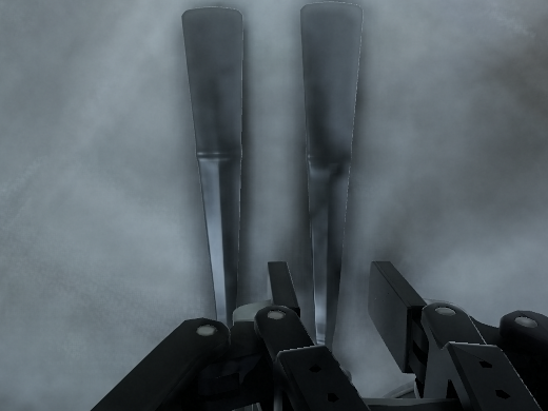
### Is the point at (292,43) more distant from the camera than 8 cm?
Yes.

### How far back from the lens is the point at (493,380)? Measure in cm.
9.0 cm.

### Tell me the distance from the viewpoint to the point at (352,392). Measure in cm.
8.5 cm.

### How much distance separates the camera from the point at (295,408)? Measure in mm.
86 mm.

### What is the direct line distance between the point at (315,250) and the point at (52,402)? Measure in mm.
121 mm.

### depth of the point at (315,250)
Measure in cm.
16.6 cm.

